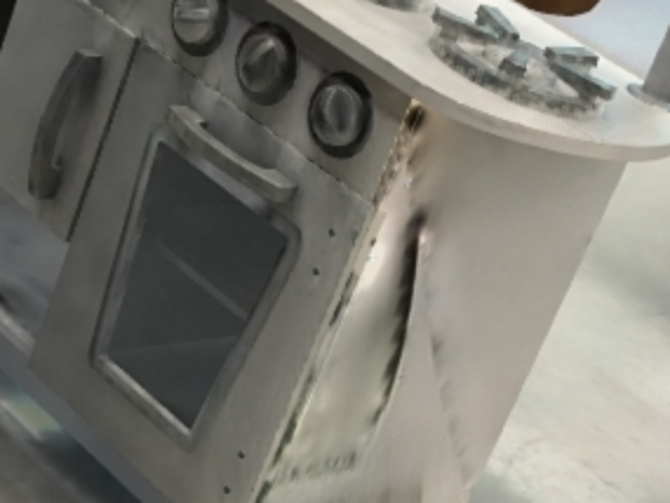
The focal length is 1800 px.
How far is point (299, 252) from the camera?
1247 millimetres

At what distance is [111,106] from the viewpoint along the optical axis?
1362 mm

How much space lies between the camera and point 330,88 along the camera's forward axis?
1213 millimetres

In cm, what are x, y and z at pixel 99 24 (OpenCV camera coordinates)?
(-17.8, -17.2, 136.7)

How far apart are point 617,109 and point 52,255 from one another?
578 mm

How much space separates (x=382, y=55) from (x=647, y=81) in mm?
258

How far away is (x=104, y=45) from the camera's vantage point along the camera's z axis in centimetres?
136.4

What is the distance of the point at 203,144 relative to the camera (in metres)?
1.26

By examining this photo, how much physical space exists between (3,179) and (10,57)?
0.321ft

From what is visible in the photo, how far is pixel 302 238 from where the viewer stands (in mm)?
1245

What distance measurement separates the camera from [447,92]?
3.830 ft

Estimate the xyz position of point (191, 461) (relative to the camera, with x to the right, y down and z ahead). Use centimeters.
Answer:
(-10.5, 15.5, 132.8)

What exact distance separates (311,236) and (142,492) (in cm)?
32.3

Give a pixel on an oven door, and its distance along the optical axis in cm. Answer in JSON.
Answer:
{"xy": [191, 374], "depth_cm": 133.5}

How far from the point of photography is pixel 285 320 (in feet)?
4.13
